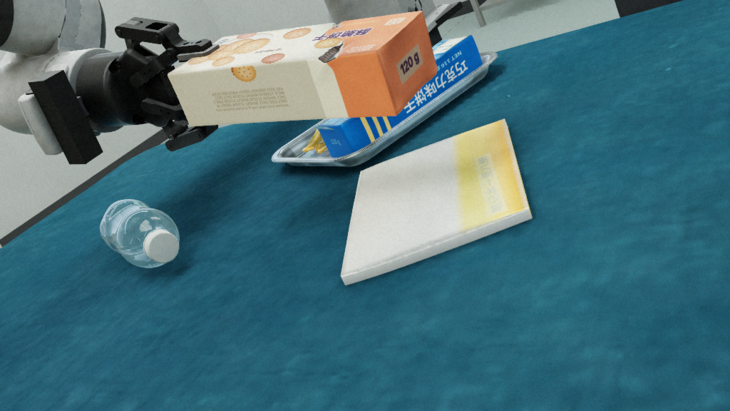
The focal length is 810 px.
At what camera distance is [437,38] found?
1.353 m

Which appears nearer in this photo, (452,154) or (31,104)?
(452,154)

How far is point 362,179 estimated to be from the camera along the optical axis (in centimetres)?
76.4

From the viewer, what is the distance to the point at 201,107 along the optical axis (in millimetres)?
720

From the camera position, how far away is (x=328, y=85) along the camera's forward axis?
64.1cm

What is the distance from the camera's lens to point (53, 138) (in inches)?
31.44

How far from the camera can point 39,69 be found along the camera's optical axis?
0.852 m

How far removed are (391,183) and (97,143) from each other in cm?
30.7

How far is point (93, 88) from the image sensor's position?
0.800 meters

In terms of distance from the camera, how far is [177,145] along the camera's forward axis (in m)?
0.817

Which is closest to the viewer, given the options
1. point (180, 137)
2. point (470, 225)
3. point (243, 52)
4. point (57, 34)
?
point (470, 225)

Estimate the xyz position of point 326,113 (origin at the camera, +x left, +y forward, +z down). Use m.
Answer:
(0.032, 0.658, -0.075)

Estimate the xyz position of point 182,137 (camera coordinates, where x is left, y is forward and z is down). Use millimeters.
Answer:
(182, 807, -68)

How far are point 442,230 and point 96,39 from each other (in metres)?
0.516

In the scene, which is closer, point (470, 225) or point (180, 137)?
point (470, 225)

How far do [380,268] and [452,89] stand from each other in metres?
0.351

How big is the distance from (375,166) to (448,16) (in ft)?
2.148
